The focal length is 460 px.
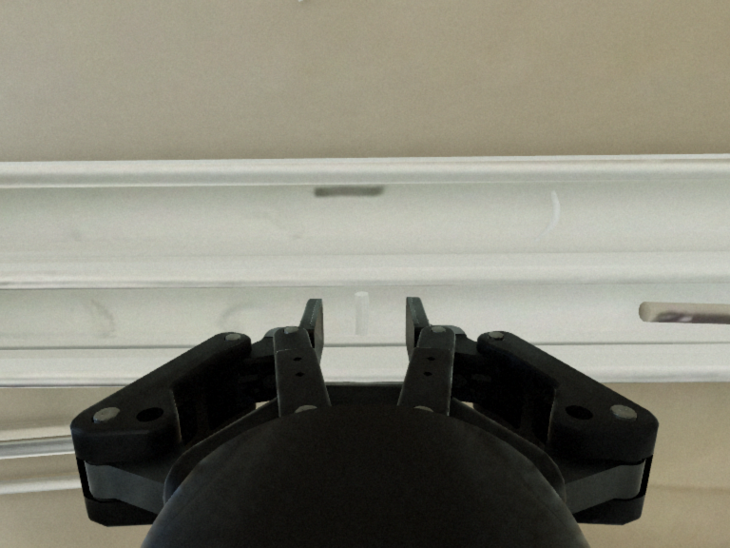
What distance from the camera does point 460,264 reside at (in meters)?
0.188

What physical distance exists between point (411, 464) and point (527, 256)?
0.160 meters

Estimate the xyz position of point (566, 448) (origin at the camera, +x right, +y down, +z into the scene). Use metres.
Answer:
(0.046, 0.040, 0.104)

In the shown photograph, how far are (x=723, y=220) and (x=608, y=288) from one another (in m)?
0.055

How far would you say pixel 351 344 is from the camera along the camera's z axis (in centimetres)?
21.7

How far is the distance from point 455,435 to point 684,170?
0.164 meters

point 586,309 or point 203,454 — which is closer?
point 203,454

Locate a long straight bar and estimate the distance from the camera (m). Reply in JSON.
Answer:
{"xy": [24, 429], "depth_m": 0.256}

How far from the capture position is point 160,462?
0.341 feet

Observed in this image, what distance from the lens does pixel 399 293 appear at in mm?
209

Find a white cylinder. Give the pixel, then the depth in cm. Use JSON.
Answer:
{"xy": [362, 310], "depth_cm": 20.5}

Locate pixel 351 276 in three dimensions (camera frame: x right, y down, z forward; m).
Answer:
(-0.006, 0.001, 0.184)

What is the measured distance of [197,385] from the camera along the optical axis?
0.425ft

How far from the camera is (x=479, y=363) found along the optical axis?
0.146 metres

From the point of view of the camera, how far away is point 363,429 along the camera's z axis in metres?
0.062

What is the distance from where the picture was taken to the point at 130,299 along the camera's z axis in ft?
0.690

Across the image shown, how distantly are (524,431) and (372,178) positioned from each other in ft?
0.332
